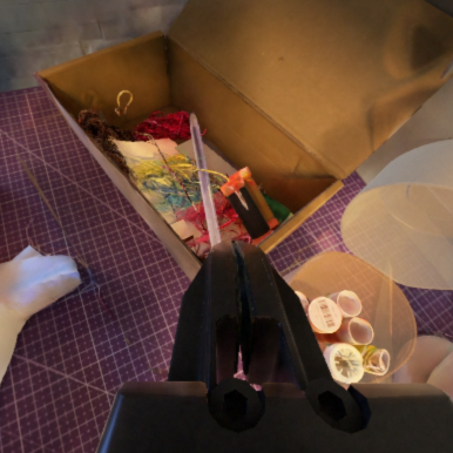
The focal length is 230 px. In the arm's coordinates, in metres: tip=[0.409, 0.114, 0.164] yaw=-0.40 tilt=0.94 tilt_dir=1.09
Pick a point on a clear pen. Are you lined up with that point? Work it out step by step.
Clear pen: at (214, 241)
Going straight down, the gripper lands at: (213, 282)
Gap right in the picture ≈ -0.003 m
Gap up in the picture ≈ 0.024 m
Picture right, in the arm's axes = (cos(yaw), sin(yaw)) = (cos(-0.40), sin(-0.40)) = (0.921, -0.389)
Picture up, in the arm's axes = (-sin(yaw), cos(yaw)) = (0.389, 0.921)
Move = gap right × picture right + gap up × picture up = -0.003 × (0.921, -0.389) + 0.024 × (0.389, 0.921) = (0.007, 0.023) m
Target = tip + move = (0.409, 0.114) + (0.007, 0.023) = (0.416, 0.137) m
Length of the move = √(0.007² + 0.023²) = 0.024 m
Lined up (within 0.02 m)? 0.024 ≥ 0.02, so no
